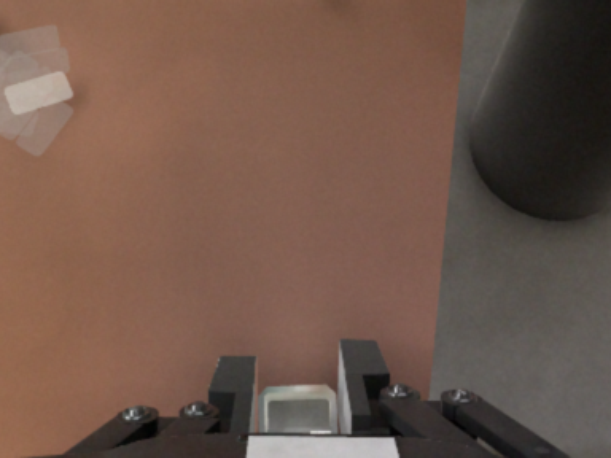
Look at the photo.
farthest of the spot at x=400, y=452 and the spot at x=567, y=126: spot at x=567, y=126
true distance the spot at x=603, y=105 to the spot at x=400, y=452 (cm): 44
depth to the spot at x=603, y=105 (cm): 52
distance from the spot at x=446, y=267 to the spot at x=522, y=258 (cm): 6
